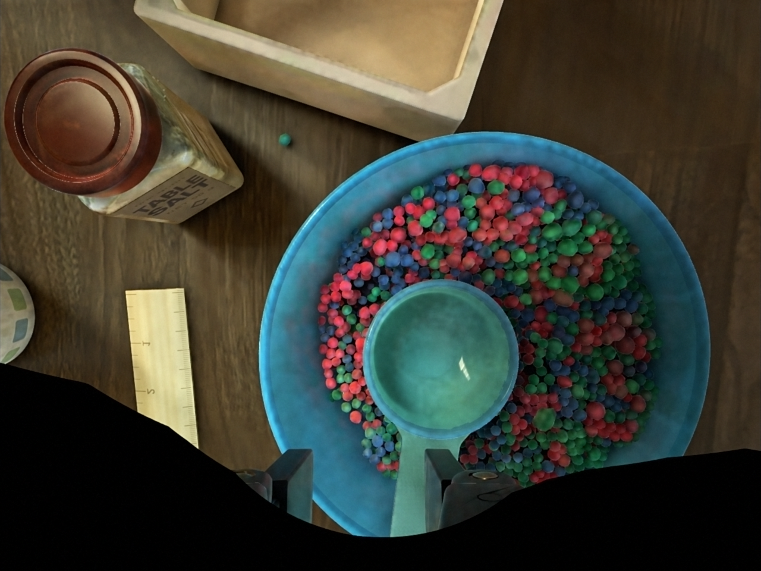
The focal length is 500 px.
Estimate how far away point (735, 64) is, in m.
0.247
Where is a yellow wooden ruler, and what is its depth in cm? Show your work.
Position in the image: (162, 325)
Endpoints: (133, 372), (191, 367)
Size in pixels = √((191 - 133)² + (372 - 367)²) = 58 px
Actual size ≈ 3.1 cm
Depth = focal length × actual size / size in pixels = 500 × 3.1 / 58 = 26.7 cm
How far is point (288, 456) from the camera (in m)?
0.125
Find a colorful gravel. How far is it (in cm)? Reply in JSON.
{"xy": [546, 311], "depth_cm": 21.6}
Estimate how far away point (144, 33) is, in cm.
24.8
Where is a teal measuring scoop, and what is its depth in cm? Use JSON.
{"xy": [431, 345], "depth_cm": 22.3}
